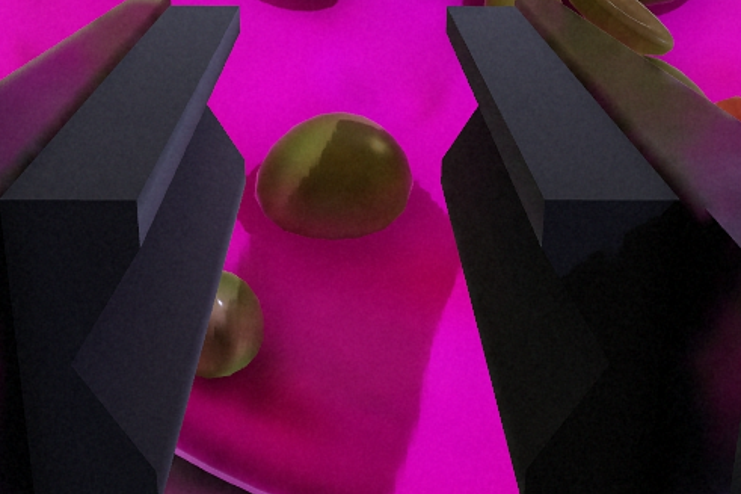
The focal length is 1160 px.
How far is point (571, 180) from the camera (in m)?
0.067
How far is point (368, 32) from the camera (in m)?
0.160
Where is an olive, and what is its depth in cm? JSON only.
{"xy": [356, 200], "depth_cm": 13.9}
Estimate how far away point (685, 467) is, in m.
0.063
